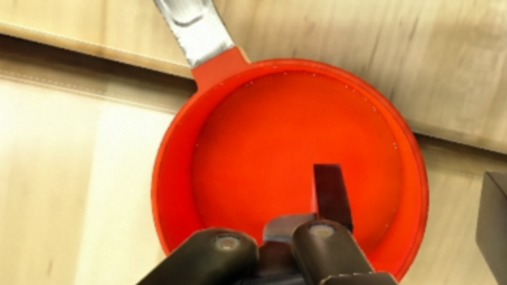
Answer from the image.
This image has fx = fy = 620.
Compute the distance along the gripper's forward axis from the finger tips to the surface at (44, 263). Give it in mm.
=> For the fingertips to be even with the surface at (44, 263), the arm must advance 31 mm.
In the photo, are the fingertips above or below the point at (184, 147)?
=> The fingertips appear below the point at (184, 147) in the photo.
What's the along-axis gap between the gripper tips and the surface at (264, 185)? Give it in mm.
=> The along-axis distance from the fingertips to the surface at (264, 185) works out to 24 mm.
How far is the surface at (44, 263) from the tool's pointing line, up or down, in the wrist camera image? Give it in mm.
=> Measured in the wrist cam image, the surface at (44, 263)'s vertical distance from the end effector's aim line is 39 mm down.
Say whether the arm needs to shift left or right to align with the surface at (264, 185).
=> Horizontally, the surface at (264, 185) is offset from the gripper to the left.
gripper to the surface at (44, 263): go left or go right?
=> Relative to my fingers, the surface at (44, 263) is on my left.
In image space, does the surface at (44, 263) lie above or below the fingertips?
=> The surface at (44, 263) appears below the fingertips in the photo.
